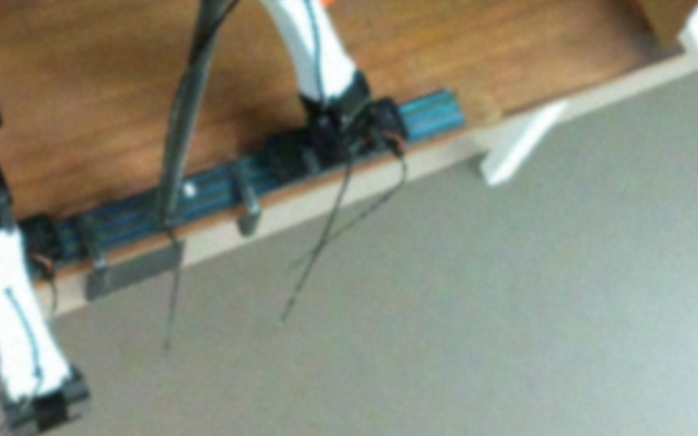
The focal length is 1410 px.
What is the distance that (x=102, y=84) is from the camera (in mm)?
1976

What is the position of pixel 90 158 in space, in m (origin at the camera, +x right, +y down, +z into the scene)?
(-0.355, -0.082, 1.939)

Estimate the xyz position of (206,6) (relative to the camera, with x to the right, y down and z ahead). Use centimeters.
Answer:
(-13.1, -19.6, 129.5)

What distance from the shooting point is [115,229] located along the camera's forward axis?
1.893 m

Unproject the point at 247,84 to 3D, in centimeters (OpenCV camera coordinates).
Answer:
(-14.5, -19.1, 201.2)

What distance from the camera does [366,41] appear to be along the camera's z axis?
6.777ft

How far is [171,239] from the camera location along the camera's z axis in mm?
1927

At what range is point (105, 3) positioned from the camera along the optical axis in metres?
2.016

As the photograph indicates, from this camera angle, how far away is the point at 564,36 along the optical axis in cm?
212.4

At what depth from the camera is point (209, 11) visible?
4.273ft

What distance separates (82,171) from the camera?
1931 mm

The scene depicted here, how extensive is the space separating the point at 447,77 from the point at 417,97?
0.070m

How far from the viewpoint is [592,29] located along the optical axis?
84.11 inches
